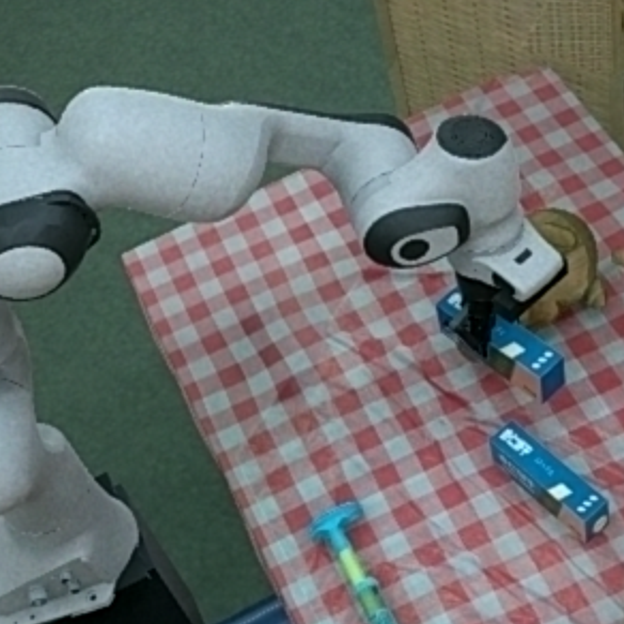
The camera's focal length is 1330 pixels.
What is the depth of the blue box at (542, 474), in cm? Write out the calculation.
True span: about 17.0 cm
Endpoints: (495, 433), (604, 528)
Apparent span = sqrt((604 - 495)^2 + (528 - 433)^2) = 145 px
Depth = focal length * true span / apparent span = 1330 * 17.0 / 145 = 155.9 cm
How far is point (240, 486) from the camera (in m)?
1.722
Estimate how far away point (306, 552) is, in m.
1.647
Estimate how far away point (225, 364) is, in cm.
184.3
